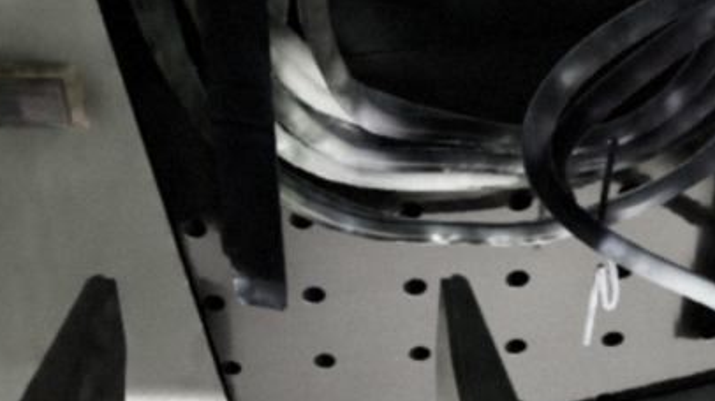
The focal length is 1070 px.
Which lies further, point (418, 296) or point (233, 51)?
point (418, 296)

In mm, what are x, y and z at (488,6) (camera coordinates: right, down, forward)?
(26, -38, 215)

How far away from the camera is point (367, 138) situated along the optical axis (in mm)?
219

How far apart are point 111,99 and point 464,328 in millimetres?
77

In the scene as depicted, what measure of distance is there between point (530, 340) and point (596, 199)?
0.162ft

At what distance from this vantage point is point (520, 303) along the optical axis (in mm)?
271

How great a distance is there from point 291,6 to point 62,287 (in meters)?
0.07

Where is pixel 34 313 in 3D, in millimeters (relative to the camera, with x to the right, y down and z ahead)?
(-60, 21, 198)

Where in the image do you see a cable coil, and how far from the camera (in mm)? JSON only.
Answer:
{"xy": [381, 136], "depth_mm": 220}

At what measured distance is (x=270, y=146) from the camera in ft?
0.68

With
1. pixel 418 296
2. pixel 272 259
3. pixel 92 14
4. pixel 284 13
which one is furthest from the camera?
pixel 418 296

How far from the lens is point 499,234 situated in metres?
0.22

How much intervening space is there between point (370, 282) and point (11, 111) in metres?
0.12

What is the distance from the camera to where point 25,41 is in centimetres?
15.9

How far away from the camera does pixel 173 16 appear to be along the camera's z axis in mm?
200

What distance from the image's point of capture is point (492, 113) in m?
0.23

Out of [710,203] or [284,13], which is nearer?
[284,13]

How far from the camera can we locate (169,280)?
0.629 ft
